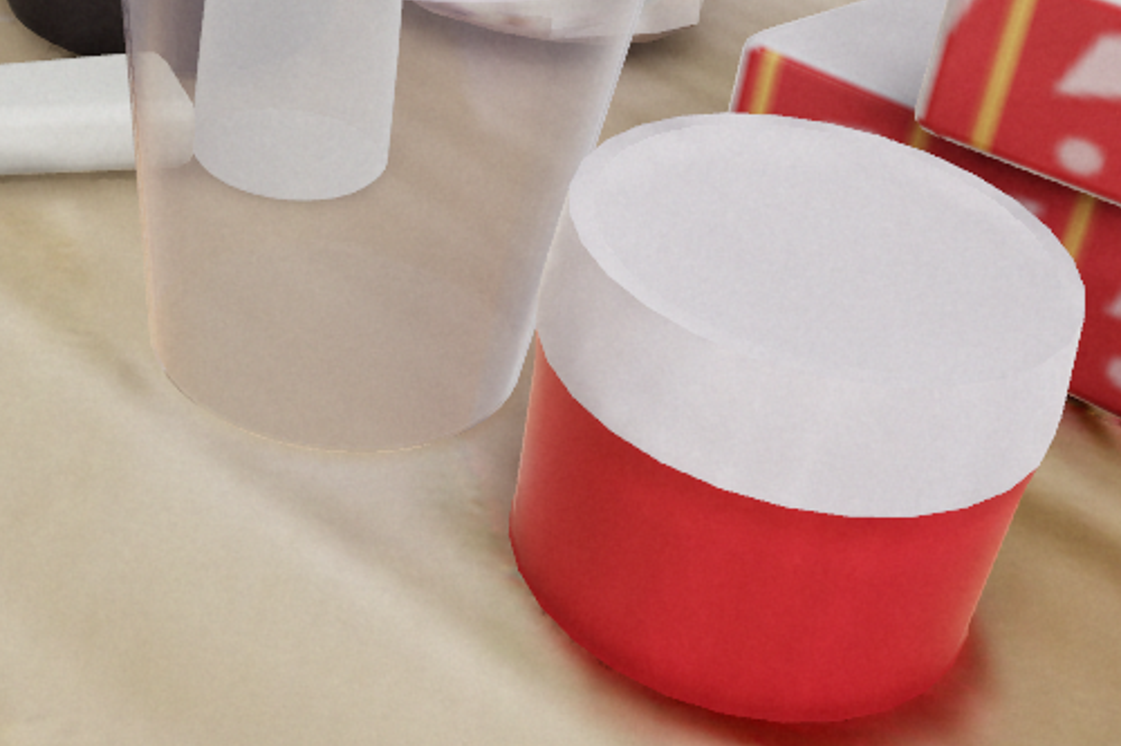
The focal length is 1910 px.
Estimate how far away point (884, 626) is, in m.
0.224
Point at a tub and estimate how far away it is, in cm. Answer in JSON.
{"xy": [743, 554], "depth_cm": 21.7}
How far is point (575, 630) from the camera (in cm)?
23.7
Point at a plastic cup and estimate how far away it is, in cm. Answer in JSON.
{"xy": [359, 1], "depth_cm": 21.8}
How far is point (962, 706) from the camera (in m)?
0.237
